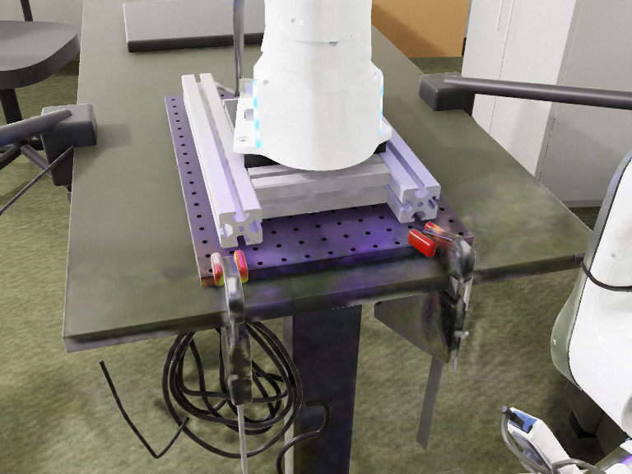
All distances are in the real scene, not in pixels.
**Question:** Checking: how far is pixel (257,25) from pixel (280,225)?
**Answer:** 68 cm

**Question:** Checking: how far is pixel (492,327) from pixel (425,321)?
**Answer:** 102 cm

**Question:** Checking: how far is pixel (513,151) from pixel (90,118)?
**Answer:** 169 cm

